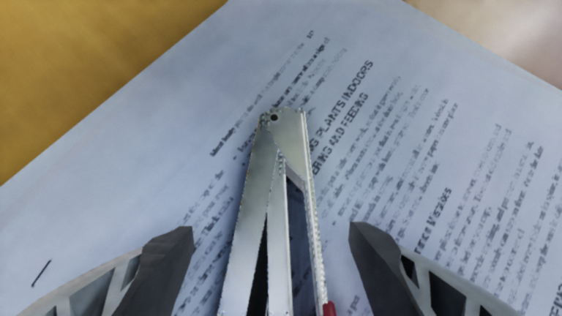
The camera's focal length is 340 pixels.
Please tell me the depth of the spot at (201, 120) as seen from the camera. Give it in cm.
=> 14.4 centimeters
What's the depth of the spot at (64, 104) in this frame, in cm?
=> 14.9 centimeters
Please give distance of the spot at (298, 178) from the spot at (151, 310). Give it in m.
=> 0.071 meters
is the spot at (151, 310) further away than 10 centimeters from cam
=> Nope
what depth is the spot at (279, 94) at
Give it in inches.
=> 5.9 inches
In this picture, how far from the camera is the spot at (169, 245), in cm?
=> 9.0 centimeters
